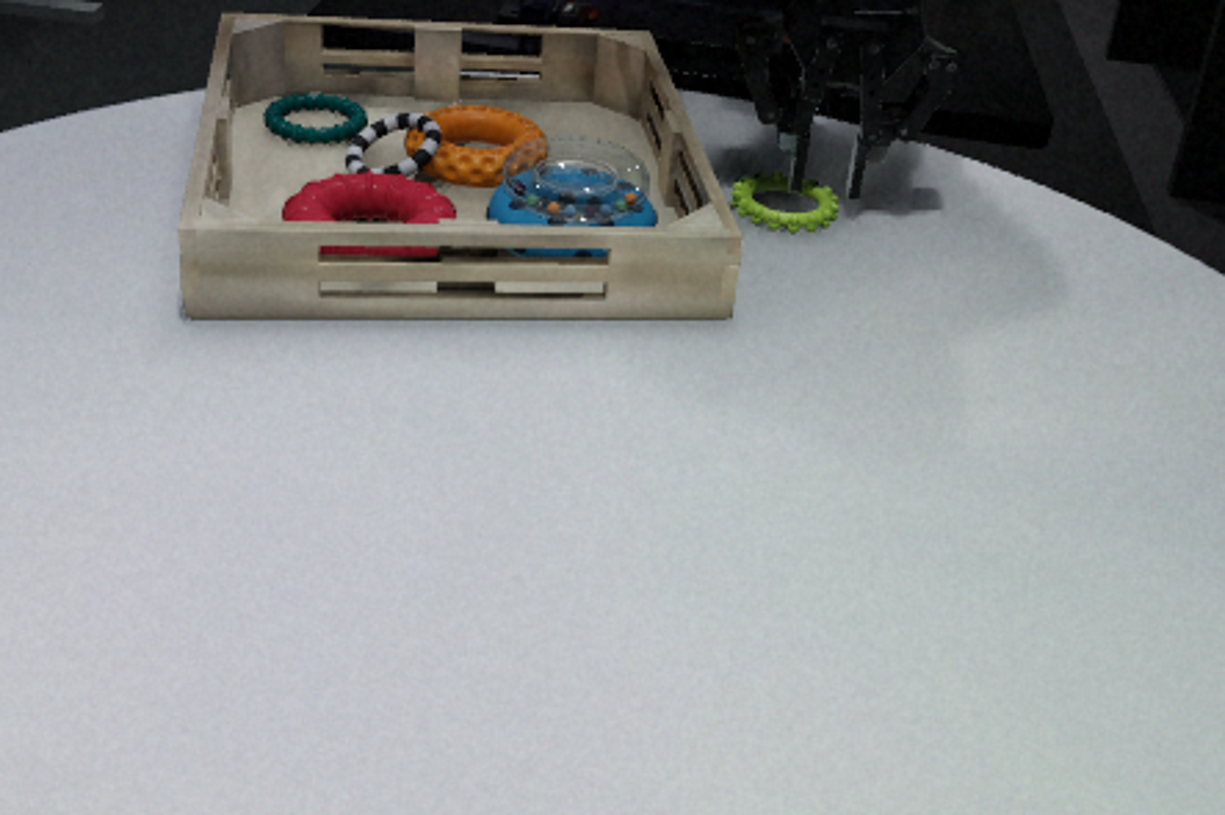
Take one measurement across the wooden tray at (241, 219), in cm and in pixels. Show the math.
Actual size ≈ 28.1 cm
Opposite edges: (191, 167), (710, 167)
Size in the image = 710 - 191 = 519 px
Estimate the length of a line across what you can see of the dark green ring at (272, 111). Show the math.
Actual size ≈ 6.4 cm
Opposite edges: (263, 120), (367, 120)
Size in the image = 367 - 263 = 104 px
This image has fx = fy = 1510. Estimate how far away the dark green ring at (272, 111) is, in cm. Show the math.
Distance = focal length * actual size / size in the image = 1510 * 6.4 / 104 = 92.9 cm
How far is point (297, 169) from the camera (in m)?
0.908
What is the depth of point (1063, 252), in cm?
94.5
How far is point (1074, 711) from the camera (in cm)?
59.5
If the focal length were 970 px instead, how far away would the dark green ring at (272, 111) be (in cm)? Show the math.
Distance = focal length * actual size / size in the image = 970 * 6.4 / 104 = 59.7 cm
